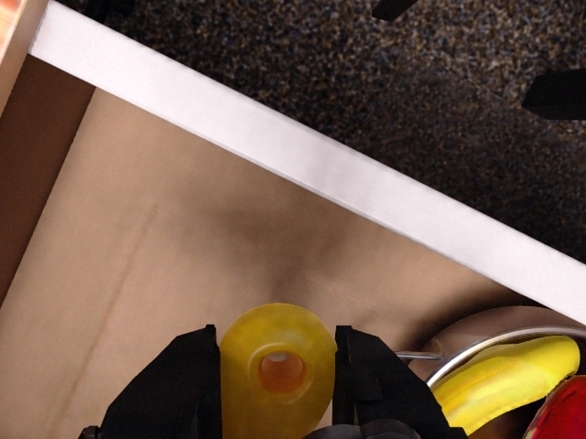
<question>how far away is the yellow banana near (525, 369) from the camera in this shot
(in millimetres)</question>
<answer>~207 millimeters</answer>
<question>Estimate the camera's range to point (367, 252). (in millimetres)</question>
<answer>~228 millimeters</answer>
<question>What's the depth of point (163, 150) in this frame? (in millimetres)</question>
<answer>~216 millimeters</answer>
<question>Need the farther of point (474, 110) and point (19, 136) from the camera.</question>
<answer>Point (474, 110)</answer>
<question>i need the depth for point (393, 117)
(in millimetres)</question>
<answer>~663 millimeters</answer>
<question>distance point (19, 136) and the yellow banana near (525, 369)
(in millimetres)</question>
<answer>~167 millimeters</answer>
